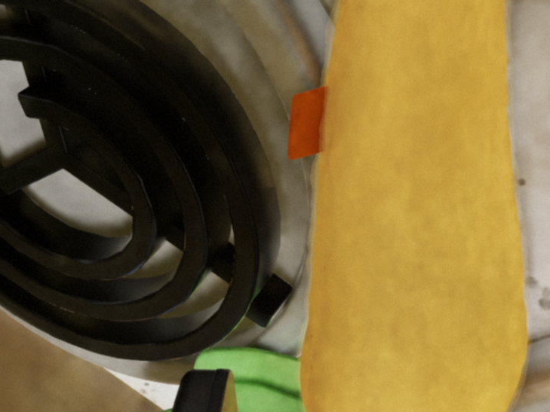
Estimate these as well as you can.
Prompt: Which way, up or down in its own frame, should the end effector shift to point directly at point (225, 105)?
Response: up

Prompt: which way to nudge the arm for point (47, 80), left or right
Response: left

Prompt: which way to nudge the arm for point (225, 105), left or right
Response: left

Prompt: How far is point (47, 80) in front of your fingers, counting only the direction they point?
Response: roughly 0.063 metres

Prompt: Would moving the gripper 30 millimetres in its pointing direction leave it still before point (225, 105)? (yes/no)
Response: yes

